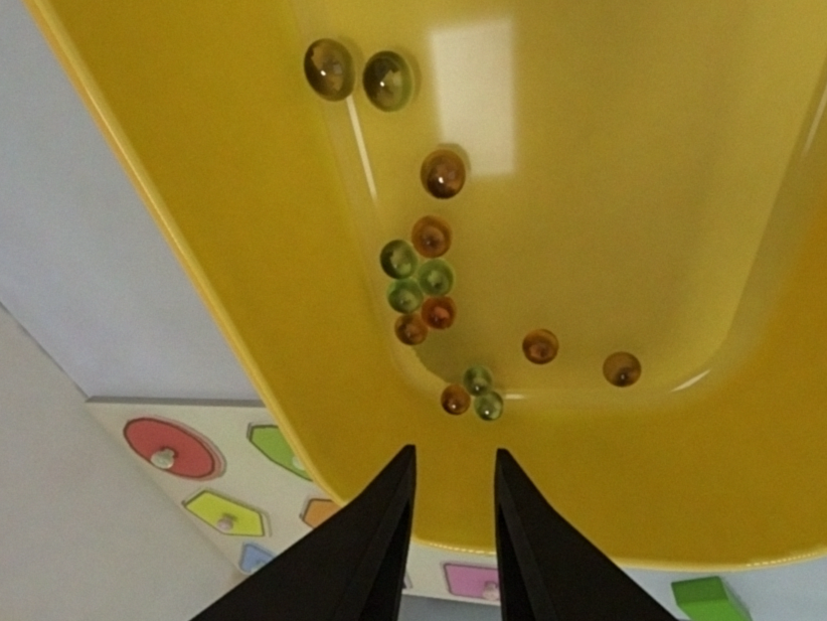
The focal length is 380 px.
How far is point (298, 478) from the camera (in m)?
0.22
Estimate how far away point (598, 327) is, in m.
0.14
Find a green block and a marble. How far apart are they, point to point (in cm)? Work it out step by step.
Green block: pixel (726, 612), depth ≈ 23.1 cm
Marble: pixel (391, 78), depth ≈ 9.0 cm
Gap in the image plane ≈ 28.9 cm
Depth gap = 23.1 − 9.0 = 14.1 cm
Straight-line distance = √(gap in the image plane² + depth gap²) = √(28.9² + 14.1²) = 32.2 cm
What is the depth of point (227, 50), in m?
0.08
